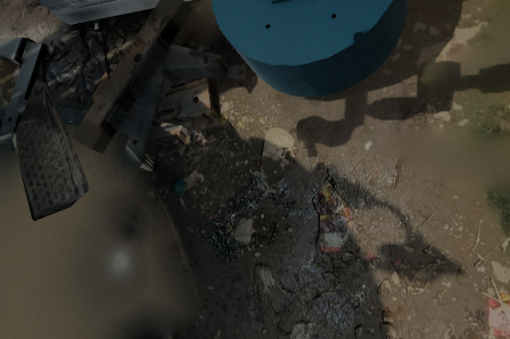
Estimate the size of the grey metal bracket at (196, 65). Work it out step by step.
Actual span ≈ 22.7 cm
Opposite edges: (166, 60), (227, 72)
Span in the image = √((227 − 166)² + (72 − 60)²) = 62 px
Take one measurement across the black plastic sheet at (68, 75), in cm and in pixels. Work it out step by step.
Actual span ≈ 33.3 cm
Opposite edges: (60, 104), (83, 27)
Span in the image = √((83 − 60)² + (104 − 27)²) = 80 px
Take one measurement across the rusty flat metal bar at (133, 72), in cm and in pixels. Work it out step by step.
Actual span ≈ 12.3 cm
Opposite edges: (119, 63), (147, 81)
Span in the image = √((147 − 119)² + (81 − 63)²) = 33 px
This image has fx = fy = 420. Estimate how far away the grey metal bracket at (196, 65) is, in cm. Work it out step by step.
Depth = focal length × actual span ÷ span in the image = 420 × 22.7 ÷ 62 = 153.8 cm
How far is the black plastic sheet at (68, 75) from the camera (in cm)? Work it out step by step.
Depth = focal length × actual span ÷ span in the image = 420 × 33.3 ÷ 80 = 174.8 cm
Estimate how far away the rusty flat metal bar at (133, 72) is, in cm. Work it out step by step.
Depth = focal length × actual span ÷ span in the image = 420 × 12.3 ÷ 33 = 156.5 cm
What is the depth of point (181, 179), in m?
1.52
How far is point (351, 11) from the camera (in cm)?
109.4
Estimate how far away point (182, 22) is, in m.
1.50
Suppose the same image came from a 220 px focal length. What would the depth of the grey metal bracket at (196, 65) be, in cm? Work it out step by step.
Depth = focal length × actual span ÷ span in the image = 220 × 22.7 ÷ 62 = 80.5 cm
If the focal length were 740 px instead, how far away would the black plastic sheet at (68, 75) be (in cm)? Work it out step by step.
Depth = focal length × actual span ÷ span in the image = 740 × 33.3 ÷ 80 = 308.0 cm
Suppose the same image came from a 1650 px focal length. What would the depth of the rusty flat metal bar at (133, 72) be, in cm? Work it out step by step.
Depth = focal length × actual span ÷ span in the image = 1650 × 12.3 ÷ 33 = 615.0 cm
